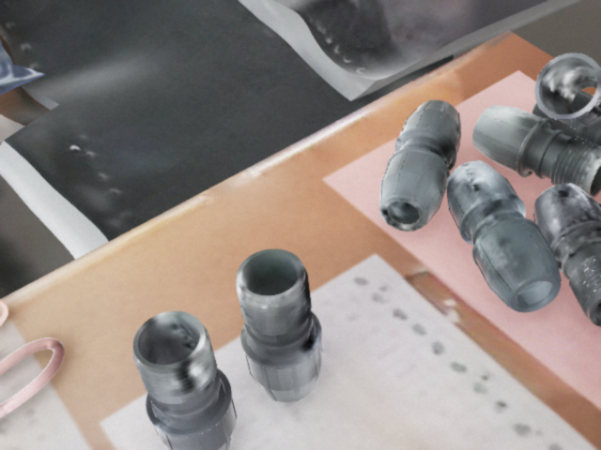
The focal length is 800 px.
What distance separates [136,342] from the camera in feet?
1.30

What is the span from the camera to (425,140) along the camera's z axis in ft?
1.91

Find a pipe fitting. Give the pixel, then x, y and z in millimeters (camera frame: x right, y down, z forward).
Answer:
(280, 289), at (-11, 36, 446)

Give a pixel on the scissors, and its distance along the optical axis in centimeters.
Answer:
(57, 350), 51.1 centimeters

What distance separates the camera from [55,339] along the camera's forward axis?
20.41 inches

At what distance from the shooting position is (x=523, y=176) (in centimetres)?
59.2

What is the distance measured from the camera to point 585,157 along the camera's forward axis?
551 millimetres

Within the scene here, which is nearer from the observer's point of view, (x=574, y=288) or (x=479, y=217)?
(x=574, y=288)

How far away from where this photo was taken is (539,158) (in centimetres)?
56.8

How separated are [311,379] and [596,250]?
19.2 centimetres

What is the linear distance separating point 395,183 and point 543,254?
0.368ft

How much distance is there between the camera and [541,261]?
1.592 ft

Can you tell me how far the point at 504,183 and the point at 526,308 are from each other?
0.09 m

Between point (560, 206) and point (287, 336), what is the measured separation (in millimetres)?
206

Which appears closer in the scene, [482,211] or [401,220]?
[482,211]

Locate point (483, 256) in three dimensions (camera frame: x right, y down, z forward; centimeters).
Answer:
(11.6, 2.0, 50.7)

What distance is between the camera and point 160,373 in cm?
38.6

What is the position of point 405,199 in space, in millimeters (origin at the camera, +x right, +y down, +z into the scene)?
(71, -17, 540)

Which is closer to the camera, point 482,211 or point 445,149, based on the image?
point 482,211
